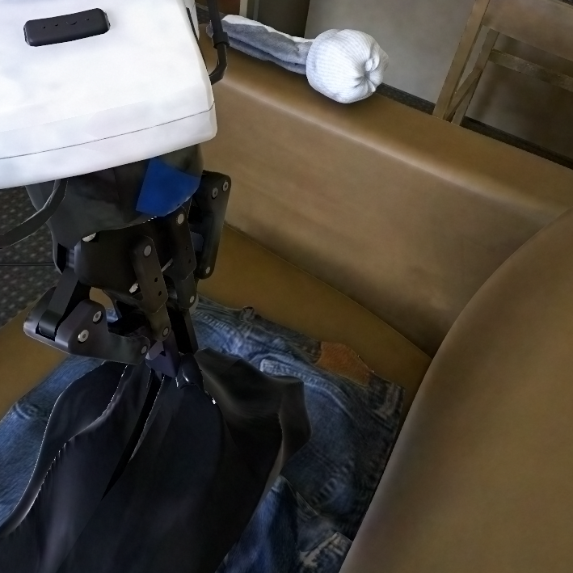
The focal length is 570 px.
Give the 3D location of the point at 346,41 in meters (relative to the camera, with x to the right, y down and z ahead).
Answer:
(0.068, -0.279, 0.652)

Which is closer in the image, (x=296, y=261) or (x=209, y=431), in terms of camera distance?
(x=209, y=431)

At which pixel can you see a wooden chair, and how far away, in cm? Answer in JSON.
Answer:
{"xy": [570, 34], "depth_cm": 121.1}

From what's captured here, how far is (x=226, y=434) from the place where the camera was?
329mm

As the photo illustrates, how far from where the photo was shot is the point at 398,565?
388 millimetres

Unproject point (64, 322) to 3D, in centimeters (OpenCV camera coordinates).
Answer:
(-9.1, 1.5, 23.5)

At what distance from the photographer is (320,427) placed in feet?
2.065

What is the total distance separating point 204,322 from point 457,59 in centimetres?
104.6

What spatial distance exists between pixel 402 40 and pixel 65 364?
1.790 m

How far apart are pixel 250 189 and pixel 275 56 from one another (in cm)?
18.6

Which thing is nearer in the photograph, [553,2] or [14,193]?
[553,2]

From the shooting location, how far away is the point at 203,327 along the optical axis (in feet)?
2.195

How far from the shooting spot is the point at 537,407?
38.1cm

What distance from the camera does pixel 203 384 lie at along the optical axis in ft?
1.061

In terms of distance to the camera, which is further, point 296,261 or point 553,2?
point 553,2

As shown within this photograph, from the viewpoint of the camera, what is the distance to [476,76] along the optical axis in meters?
1.760

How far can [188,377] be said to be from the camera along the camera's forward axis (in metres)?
0.322

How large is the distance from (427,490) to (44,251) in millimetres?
1222
